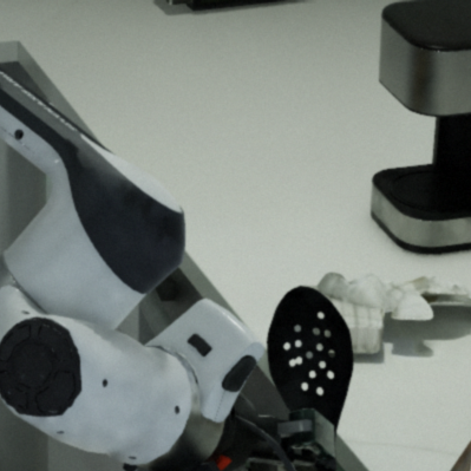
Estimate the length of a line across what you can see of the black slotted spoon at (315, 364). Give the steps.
True span ≈ 7.0 cm
Edge pixels: (268, 353), (351, 373)
Span in pixels = √((351 - 268)² + (373 - 353)²) = 85 px
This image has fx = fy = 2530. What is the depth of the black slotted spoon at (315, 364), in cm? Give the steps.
Distance = focal length · true span / span in pixels = 2530 · 7.0 / 85 = 208.4 cm
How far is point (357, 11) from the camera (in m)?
3.50
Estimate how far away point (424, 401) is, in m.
2.56
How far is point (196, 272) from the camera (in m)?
2.80
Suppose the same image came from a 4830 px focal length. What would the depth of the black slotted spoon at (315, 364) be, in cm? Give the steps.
Distance = focal length · true span / span in pixels = 4830 · 7.0 / 85 = 397.8 cm
